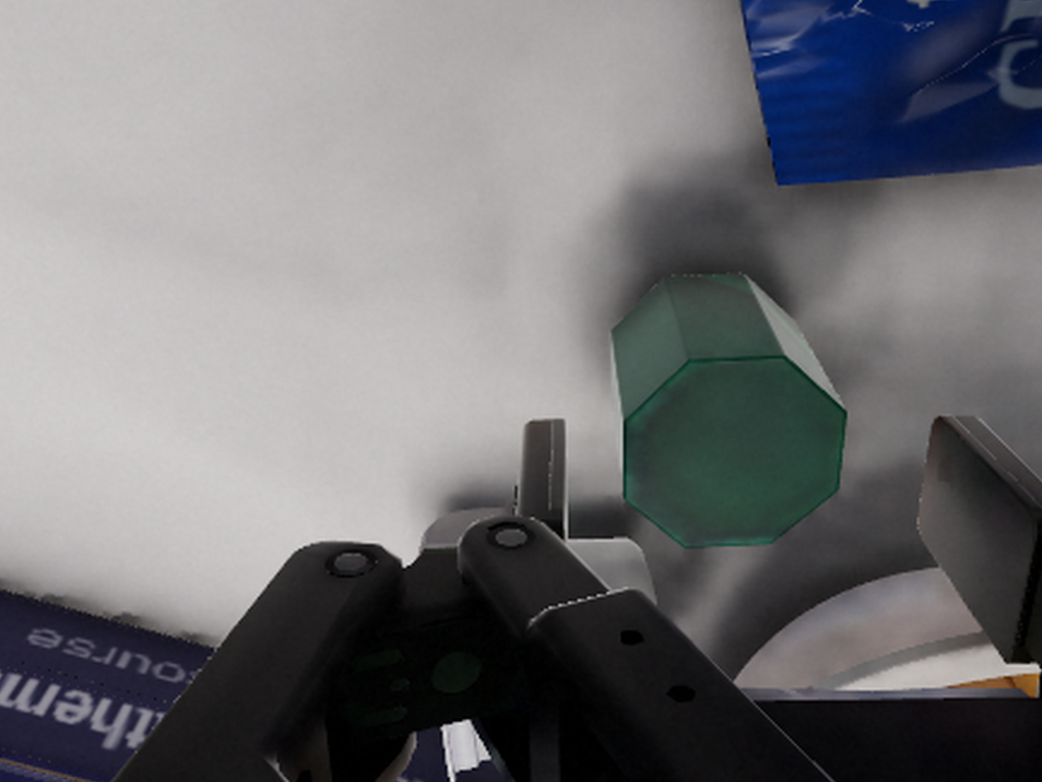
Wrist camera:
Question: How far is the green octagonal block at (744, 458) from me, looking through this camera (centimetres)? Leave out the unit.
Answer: 17.4

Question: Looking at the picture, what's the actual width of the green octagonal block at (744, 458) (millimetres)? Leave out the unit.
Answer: 39

